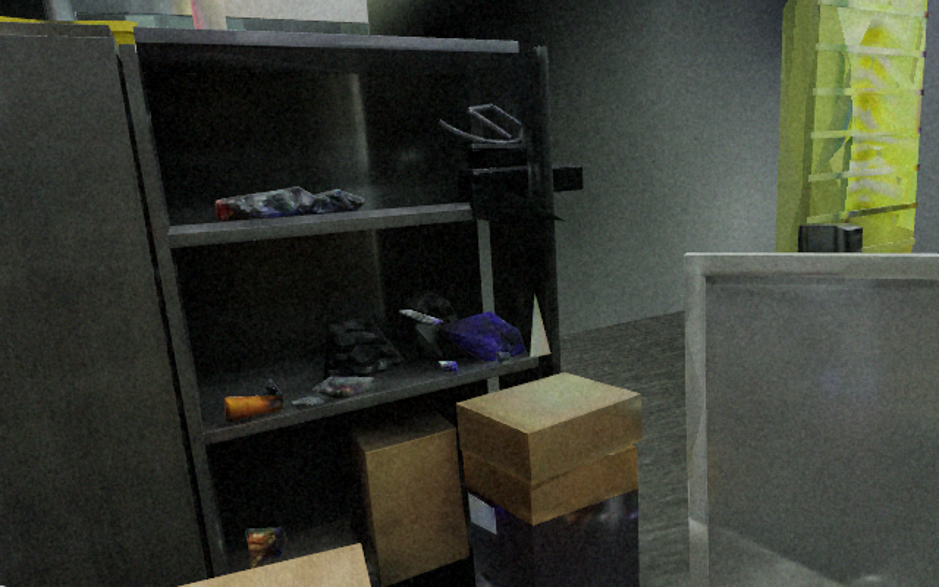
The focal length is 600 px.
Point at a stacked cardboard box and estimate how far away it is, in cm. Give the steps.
Position in the image: (512, 427)
Endpoints: (465, 451), (641, 402)
Apparent span = sqrt((641 - 465)^2 + (451 - 402)^2) = 183 px
Physical span: about 39.0 cm
Distance = focal length * physical span / apparent span = 600 * 39.0 / 183 = 127.9 cm
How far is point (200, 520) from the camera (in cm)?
117.8
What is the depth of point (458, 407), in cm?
130.5
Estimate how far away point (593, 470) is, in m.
1.236
